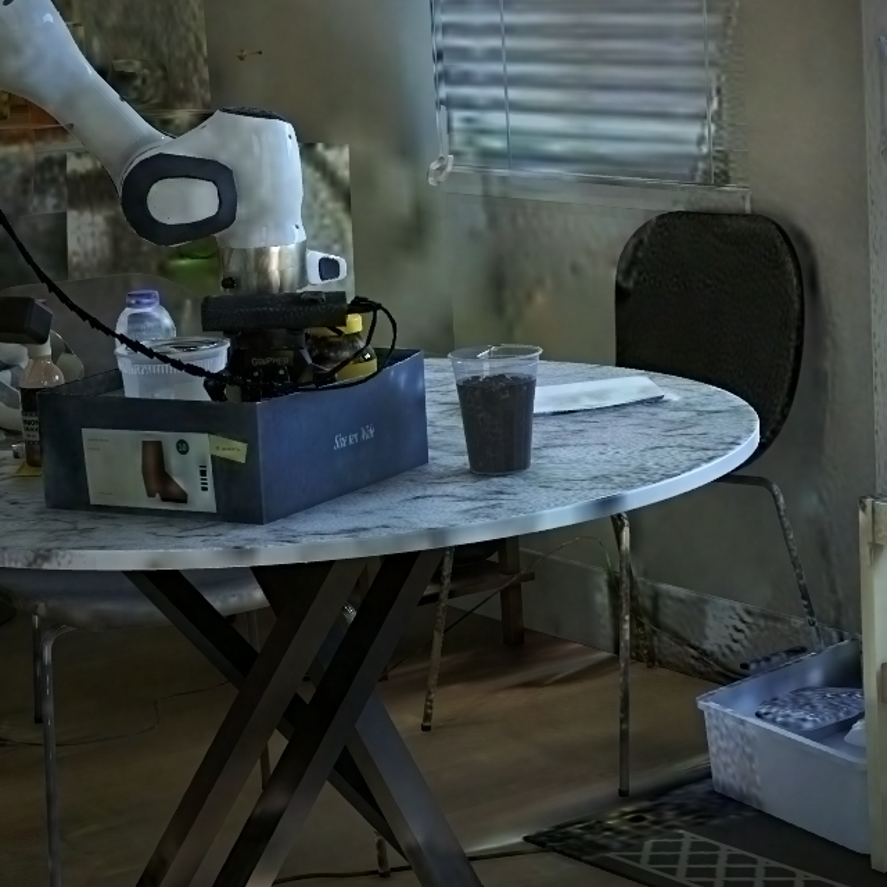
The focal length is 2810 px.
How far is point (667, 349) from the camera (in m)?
4.585
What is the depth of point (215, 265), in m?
4.688
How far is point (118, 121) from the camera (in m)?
2.798
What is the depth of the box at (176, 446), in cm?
285.4
